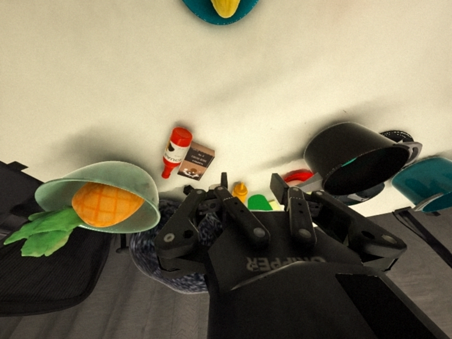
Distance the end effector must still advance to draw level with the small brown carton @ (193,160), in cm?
8.1 centimetres
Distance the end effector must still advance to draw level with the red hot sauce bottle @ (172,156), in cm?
6.0 centimetres
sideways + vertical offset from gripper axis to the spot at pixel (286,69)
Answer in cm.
right by 5.3 centimetres; up by 13.2 centimetres
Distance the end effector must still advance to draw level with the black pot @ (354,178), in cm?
7.5 centimetres
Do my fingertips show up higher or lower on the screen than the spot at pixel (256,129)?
lower
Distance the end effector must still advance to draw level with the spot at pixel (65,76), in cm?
4.7 centimetres
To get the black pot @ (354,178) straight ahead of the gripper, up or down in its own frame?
down
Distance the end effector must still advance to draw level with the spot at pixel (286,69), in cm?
5.9 centimetres
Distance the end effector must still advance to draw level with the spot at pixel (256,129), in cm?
8.8 centimetres
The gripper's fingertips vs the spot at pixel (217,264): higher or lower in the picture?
higher
